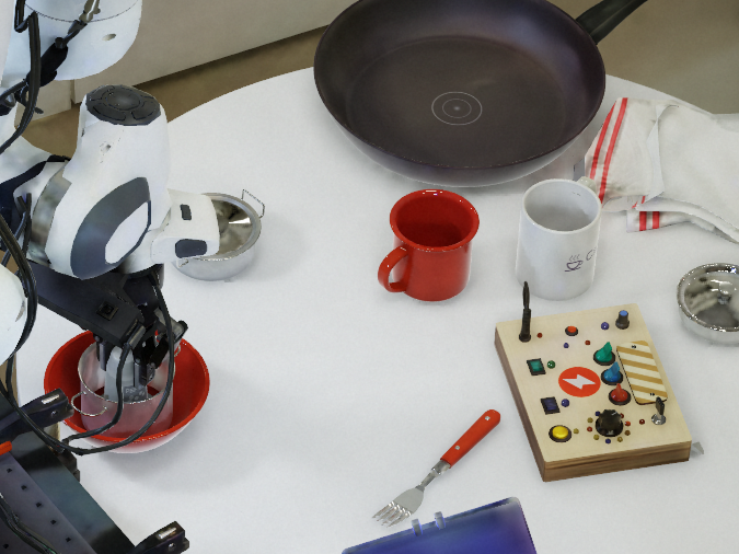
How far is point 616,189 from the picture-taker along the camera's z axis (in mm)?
3727

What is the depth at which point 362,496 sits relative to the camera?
3.456 meters

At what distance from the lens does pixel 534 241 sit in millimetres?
3614

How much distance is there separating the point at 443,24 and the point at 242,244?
442 mm

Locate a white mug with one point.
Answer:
[569,233]

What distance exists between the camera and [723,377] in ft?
11.783

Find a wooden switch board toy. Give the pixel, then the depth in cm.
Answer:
(615, 392), 352.0 cm

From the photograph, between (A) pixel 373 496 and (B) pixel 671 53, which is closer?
(A) pixel 373 496

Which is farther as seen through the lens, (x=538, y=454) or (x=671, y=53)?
(x=671, y=53)

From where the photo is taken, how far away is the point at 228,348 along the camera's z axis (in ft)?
11.788

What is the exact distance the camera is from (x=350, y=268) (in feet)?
12.083

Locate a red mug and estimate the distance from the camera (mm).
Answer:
(434, 230), 3685 mm

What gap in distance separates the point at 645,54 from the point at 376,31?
1.224 metres

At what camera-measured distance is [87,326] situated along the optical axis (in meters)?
3.289

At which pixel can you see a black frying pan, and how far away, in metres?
(520, 92), 3.885 metres

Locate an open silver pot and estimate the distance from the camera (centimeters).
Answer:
(245, 258), 365.9 centimeters

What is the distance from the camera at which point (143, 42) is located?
16.195ft

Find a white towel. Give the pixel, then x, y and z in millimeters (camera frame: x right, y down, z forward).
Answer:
(679, 145), at (329, -140, 3805)

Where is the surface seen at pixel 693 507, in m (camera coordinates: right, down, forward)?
(0.313, 0.223, 3.463)

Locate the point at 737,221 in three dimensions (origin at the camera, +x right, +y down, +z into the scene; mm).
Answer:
(384, -58, 3735)

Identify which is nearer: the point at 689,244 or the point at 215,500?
the point at 215,500

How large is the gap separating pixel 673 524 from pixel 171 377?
0.514 meters

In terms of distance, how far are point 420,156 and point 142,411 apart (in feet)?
1.701
